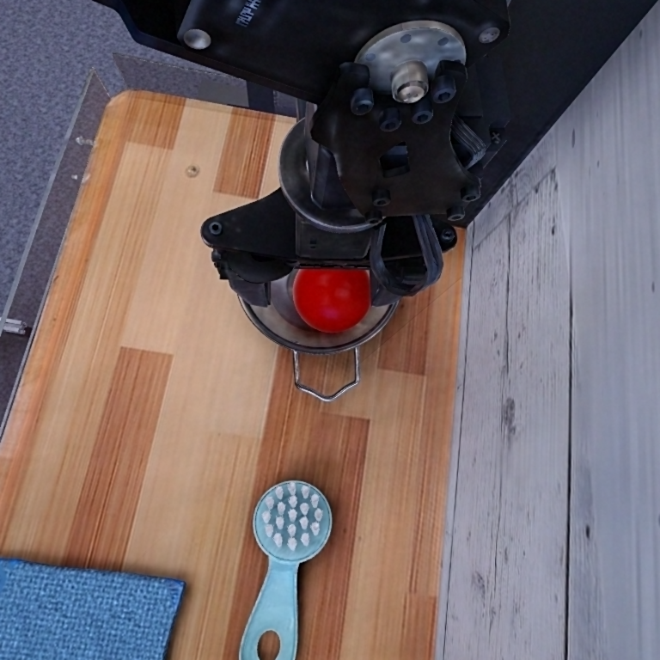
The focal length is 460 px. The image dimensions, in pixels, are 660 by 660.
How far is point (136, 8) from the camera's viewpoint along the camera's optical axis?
0.068m

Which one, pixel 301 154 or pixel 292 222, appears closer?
pixel 301 154

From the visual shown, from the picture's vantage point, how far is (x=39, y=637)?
0.226 meters

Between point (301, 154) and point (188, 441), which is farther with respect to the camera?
point (188, 441)

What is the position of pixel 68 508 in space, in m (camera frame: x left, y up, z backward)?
(0.140, -0.096, -0.247)

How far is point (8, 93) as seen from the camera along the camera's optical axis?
0.964 m

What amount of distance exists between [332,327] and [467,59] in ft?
0.602

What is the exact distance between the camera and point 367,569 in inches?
9.98

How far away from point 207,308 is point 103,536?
0.136 meters

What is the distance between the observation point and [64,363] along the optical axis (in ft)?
0.869

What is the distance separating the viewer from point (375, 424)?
0.895ft

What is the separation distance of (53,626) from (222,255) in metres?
0.203

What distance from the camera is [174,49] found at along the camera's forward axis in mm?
72

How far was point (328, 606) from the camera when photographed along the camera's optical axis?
24.7 cm

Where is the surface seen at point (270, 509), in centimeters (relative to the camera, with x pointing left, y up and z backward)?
(3.2, -9.5, -24.5)

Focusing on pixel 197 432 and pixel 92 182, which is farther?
pixel 92 182

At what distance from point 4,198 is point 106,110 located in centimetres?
78.6
